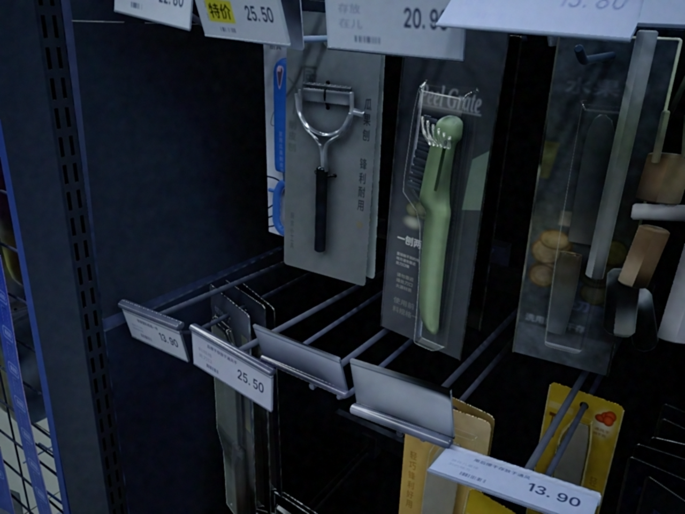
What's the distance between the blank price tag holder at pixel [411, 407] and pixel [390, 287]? 13.9 centimetres.
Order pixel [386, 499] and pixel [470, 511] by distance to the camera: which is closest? Pixel [470, 511].
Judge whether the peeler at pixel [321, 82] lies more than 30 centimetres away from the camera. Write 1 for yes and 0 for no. 1
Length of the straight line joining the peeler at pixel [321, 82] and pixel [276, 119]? 10.0 centimetres.
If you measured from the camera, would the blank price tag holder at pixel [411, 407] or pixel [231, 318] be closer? The blank price tag holder at pixel [411, 407].
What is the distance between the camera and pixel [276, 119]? 61.8 centimetres.
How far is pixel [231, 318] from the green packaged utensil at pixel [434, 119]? 34.1 centimetres.
